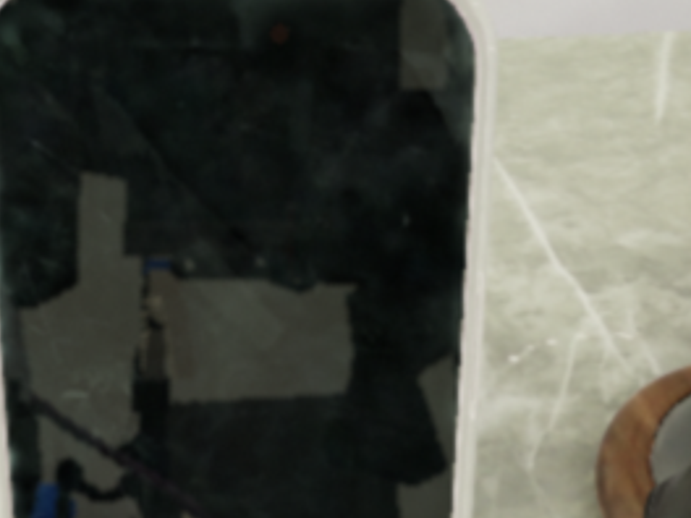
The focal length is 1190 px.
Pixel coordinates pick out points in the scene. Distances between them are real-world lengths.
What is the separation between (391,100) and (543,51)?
1.015ft

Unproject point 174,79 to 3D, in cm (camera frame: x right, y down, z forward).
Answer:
(-2.4, -2.5, 17.0)

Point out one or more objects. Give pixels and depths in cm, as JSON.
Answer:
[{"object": "black phone", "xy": [289, 249], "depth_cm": 17.6}]

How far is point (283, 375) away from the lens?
180 mm

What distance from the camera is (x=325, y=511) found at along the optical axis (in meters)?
0.18

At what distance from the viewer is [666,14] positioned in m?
0.49

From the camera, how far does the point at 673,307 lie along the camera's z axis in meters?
0.35

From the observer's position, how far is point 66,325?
176mm

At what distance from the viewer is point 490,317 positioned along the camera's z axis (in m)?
0.35

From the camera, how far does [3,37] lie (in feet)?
0.55

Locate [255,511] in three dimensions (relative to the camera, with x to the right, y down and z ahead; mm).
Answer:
(-14, 40, 184)

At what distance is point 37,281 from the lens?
0.573 feet

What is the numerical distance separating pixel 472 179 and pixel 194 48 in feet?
0.14
